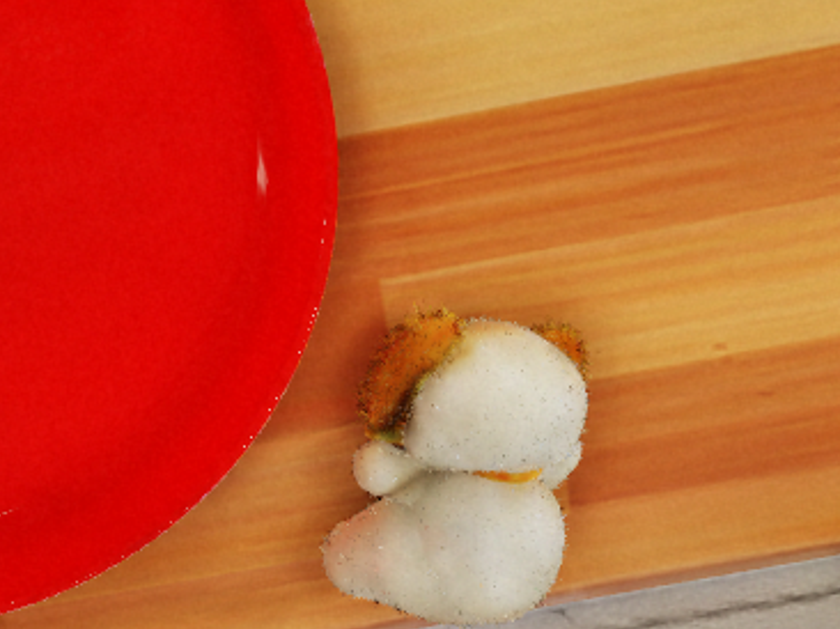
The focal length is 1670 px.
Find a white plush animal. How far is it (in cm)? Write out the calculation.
Position in the image: (478, 485)
Edges: (427, 621), (487, 321)
Size in pixels = sqrt((487 - 427)**2 + (621 - 321)**2) = 306 px
Actual size ~ 5.9 cm
Depth = focal length * actual size / size in pixels = 1670 * 5.9 / 306 = 32.2 cm
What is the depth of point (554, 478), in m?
0.328
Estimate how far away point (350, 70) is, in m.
0.303
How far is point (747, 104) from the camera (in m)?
0.309
